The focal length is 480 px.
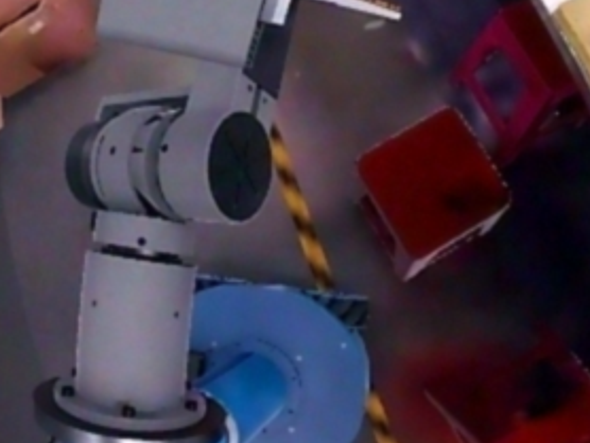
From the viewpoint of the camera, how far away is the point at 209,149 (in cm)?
31.1

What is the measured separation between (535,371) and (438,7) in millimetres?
1226

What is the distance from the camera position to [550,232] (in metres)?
1.305

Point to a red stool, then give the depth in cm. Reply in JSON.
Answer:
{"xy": [540, 81], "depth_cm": 93.0}

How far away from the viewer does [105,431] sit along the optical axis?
11.80 inches

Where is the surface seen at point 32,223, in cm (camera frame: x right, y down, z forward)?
(-100.2, 1.7, 165.2)

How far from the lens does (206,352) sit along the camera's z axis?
1.180 metres

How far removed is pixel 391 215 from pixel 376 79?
67.6 centimetres

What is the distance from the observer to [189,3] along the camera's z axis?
0.733 feet

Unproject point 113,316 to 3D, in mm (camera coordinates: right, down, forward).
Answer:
(-135, 70, 334)

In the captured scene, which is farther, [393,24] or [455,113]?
[393,24]

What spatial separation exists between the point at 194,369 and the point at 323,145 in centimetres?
76.6

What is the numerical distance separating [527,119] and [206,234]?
1000 millimetres

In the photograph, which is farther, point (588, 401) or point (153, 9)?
point (588, 401)

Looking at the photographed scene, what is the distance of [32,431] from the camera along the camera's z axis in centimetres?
156.9

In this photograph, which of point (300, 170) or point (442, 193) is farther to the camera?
point (300, 170)

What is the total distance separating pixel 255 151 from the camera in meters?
0.358

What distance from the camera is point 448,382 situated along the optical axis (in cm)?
131.7
